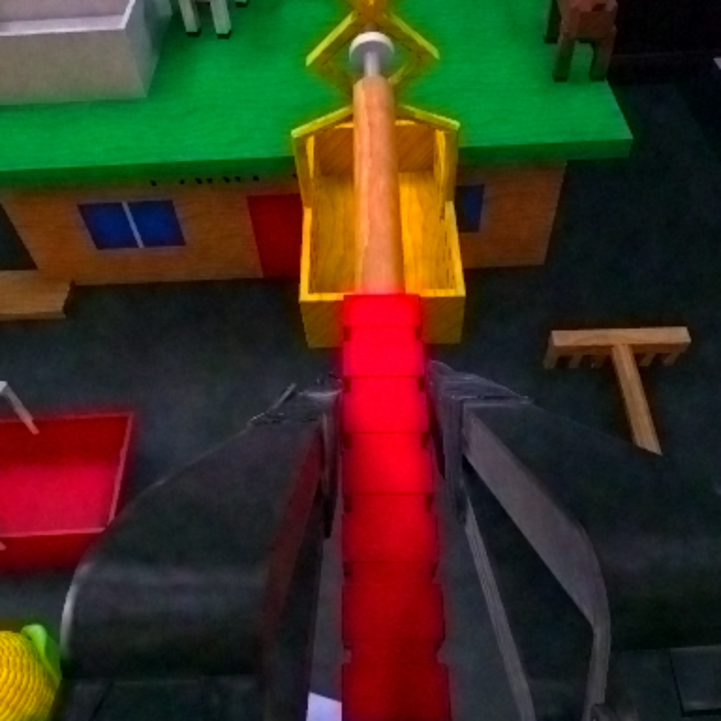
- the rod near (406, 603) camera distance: 12.0 centimeters
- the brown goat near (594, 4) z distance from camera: 30.8 centimeters
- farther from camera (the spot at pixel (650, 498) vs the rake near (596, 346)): the rake near (596, 346)
